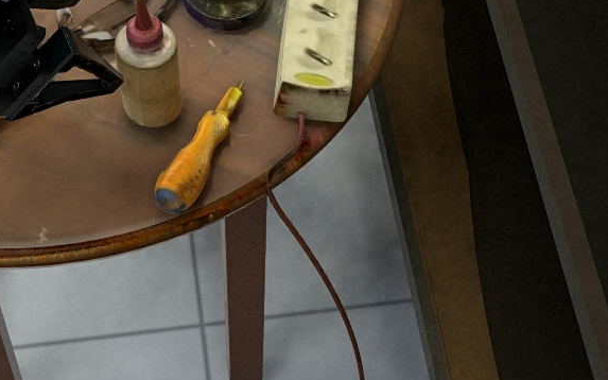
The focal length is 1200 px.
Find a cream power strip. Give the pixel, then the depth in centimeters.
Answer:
[326,16], 89.0 centimeters

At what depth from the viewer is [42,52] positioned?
70.9 cm

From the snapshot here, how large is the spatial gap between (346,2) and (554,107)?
0.175 m

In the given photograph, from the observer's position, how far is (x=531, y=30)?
886mm

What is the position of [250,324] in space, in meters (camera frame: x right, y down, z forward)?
(-0.058, 0.148, 1.320)

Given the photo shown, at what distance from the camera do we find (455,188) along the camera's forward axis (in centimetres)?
127.5

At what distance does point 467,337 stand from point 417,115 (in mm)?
266

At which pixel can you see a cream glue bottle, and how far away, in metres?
(163, 104), 0.849 metres

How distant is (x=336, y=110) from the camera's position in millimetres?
875

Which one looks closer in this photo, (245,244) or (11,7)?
(11,7)

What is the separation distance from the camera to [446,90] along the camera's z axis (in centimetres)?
133.9

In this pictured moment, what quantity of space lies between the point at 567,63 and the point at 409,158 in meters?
0.429

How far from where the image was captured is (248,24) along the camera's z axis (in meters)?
0.925

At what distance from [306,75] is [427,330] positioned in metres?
0.420

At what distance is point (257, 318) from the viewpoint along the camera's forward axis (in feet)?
4.301

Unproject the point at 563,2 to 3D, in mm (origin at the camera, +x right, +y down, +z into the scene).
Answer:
(196, -141, 901)

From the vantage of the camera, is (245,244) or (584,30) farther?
(245,244)

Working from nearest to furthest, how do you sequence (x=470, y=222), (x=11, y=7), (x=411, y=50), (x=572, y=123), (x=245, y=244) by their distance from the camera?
1. (x=11, y=7)
2. (x=572, y=123)
3. (x=245, y=244)
4. (x=470, y=222)
5. (x=411, y=50)

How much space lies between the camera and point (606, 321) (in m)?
0.770
